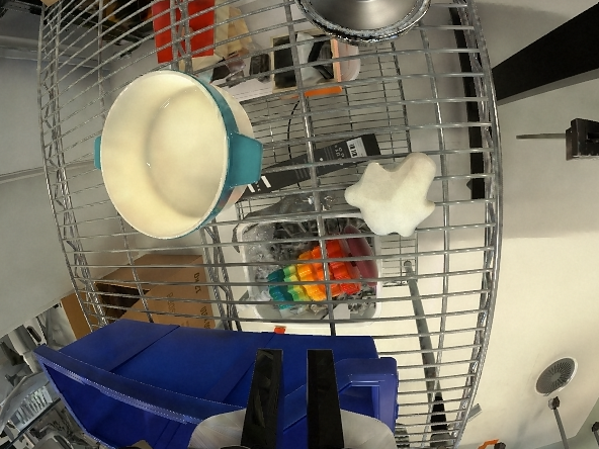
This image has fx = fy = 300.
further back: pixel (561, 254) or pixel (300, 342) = pixel (561, 254)
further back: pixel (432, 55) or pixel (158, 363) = pixel (432, 55)
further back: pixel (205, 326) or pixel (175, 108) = pixel (205, 326)
